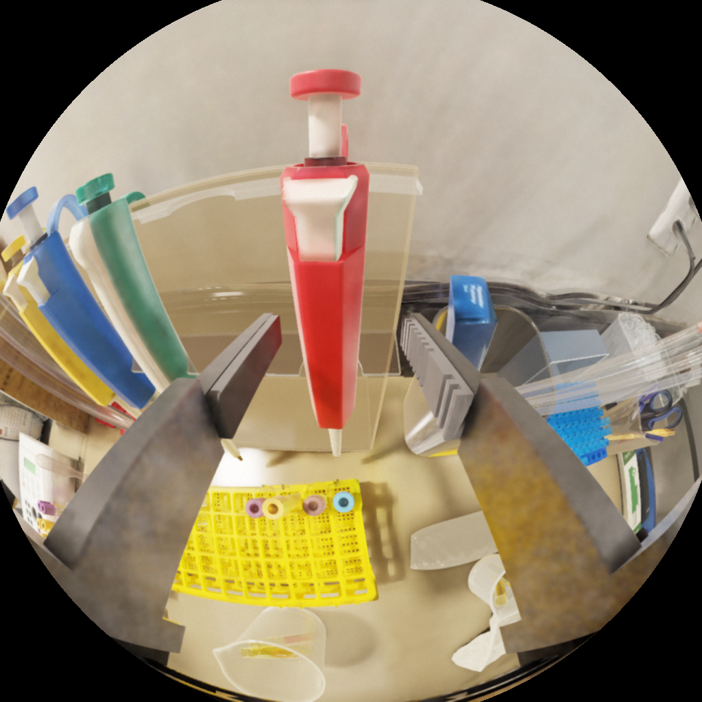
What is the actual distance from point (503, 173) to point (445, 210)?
5.1cm

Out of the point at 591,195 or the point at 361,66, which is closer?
the point at 361,66

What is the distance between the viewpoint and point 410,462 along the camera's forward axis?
0.251 metres

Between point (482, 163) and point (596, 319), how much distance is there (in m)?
0.261

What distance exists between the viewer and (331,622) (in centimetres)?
15.8

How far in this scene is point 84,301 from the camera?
0.078 meters

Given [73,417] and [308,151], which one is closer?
[308,151]

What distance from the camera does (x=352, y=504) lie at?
0.158 meters

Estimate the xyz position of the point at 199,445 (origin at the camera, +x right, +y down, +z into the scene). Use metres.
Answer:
(-0.028, 0.018, 0.040)

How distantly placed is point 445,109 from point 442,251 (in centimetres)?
11.1

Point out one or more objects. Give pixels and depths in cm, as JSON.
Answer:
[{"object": "yellow tube rack", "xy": [231, 533], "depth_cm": 18.1}, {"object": "blue pipette", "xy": [77, 319], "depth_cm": 7.5}, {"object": "red pipette", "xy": [334, 311], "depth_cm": 7.7}, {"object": "green pipette", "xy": [98, 245], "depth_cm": 5.7}]

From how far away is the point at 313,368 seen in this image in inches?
3.85

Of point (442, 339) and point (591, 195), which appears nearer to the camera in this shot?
point (442, 339)

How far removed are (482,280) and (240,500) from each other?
29.4 cm

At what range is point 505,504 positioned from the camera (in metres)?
0.031

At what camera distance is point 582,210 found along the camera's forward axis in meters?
0.127

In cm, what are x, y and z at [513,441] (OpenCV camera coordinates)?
(2.4, 1.4, 3.2)

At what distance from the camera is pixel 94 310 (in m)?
0.086
